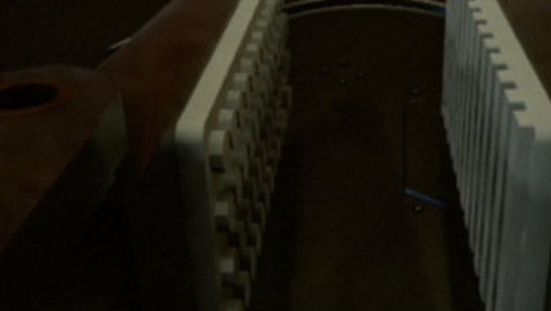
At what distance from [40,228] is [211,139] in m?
0.02

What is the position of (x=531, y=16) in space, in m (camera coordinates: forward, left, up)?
(0.073, -0.024, 0.013)

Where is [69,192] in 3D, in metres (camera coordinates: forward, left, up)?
(0.040, 0.010, -0.002)

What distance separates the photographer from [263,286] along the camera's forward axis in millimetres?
108

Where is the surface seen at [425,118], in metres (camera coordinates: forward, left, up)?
(0.124, -0.024, 0.006)

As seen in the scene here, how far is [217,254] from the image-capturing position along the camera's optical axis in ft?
0.20

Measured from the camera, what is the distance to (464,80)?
3.32 inches

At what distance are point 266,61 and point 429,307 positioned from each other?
0.04 m

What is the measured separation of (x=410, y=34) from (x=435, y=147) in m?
0.03

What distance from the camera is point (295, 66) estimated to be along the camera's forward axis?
136 millimetres

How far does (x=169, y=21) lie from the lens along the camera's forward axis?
3.00 inches

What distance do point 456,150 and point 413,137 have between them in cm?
2.9

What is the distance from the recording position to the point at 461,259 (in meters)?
0.11

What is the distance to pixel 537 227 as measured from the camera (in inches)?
2.23

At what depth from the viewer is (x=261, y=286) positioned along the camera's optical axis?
10.8 centimetres

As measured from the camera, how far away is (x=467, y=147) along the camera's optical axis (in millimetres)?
82
